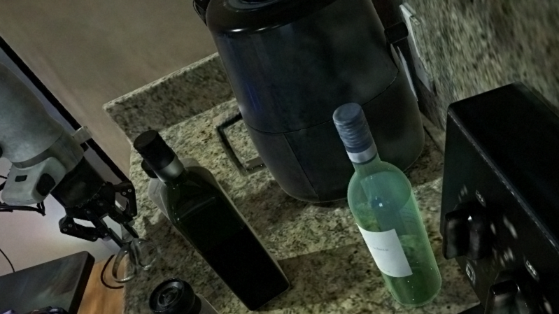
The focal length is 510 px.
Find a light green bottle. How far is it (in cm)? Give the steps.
Location: (393, 252)
Opposite edges: (352, 215), (414, 194)
Span in pixels = sqrt((414 - 352)^2 + (215 - 194)^2) = 65 px
Real span ≈ 7.2 cm
Depth = focal length * real span / span in pixels = 510 * 7.2 / 65 = 56.5 cm
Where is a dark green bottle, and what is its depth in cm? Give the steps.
Location: (183, 189)
Opposite edges: (194, 249), (242, 213)
Span in pixels = sqrt((242 - 194)^2 + (249 - 213)^2) = 60 px
Real span ≈ 7.6 cm
Depth = focal length * real span / span in pixels = 510 * 7.6 / 60 = 64.6 cm
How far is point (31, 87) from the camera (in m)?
1.109
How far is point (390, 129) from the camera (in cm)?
77.6
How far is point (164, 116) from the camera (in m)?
1.190
